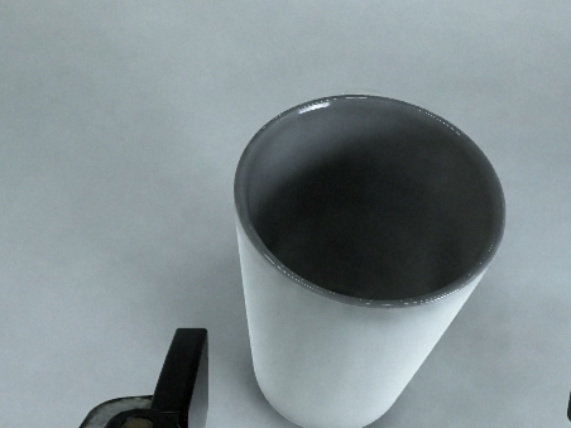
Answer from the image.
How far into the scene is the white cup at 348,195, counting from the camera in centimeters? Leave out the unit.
27

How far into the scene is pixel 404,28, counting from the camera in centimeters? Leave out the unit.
46

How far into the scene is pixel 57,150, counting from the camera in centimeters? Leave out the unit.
38

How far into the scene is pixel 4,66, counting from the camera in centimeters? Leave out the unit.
42

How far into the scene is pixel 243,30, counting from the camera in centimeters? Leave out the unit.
45

